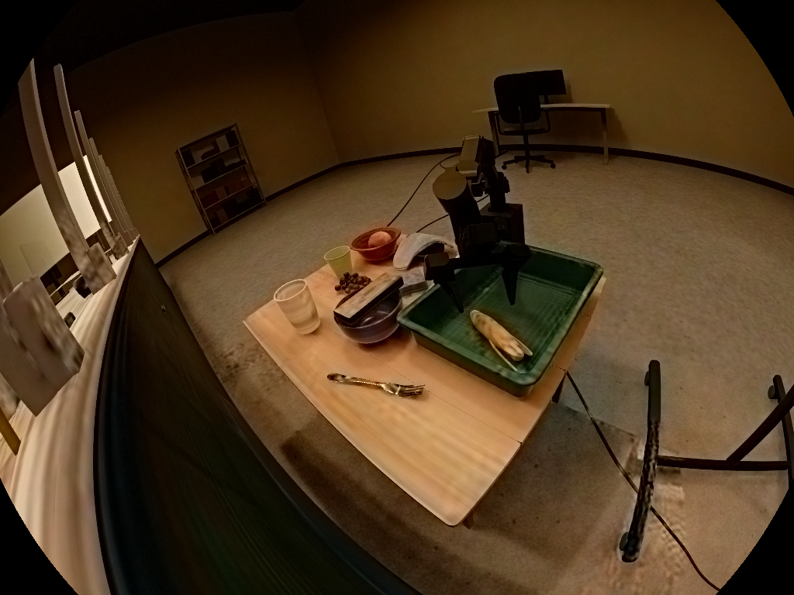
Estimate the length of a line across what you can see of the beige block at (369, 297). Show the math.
Real span: about 15.2 cm
Opposite edges: (340, 320), (399, 275)
Span in pixels = sqrt((399 - 340)^2 + (320 - 275)^2) = 74 px
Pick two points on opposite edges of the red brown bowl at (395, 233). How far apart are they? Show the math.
Real span: about 13.0 cm
Opposite edges: (356, 250), (399, 236)
Span in pixels = sqrt((399 - 356)^2 + (250 - 236)^2) = 45 px
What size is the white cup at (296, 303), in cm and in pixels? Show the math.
Real span: about 13.0 cm
Opposite edges: (286, 283), (311, 332)
Span in pixels = sqrt((311 - 286)^2 + (332 - 283)^2) = 55 px
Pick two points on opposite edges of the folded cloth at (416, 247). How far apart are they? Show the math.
Real span: about 14.9 cm
Opposite edges: (393, 258), (442, 237)
Span in pixels = sqrt((442 - 393)^2 + (258 - 237)^2) = 53 px
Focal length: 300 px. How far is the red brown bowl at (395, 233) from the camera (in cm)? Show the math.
Distance from the camera = focal length * real span / span in pixels = 300 * 13.0 / 45 = 86.7 cm
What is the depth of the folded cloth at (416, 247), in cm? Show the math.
Distance from the camera = focal length * real span / span in pixels = 300 * 14.9 / 53 = 84.3 cm
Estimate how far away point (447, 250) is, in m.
0.854
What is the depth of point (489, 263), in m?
0.503
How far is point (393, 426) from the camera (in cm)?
43.2
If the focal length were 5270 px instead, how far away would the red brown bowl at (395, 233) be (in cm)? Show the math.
Distance from the camera = focal length * real span / span in pixels = 5270 * 13.0 / 45 = 1522.4 cm
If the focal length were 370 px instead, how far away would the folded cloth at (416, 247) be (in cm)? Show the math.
Distance from the camera = focal length * real span / span in pixels = 370 * 14.9 / 53 = 104.0 cm
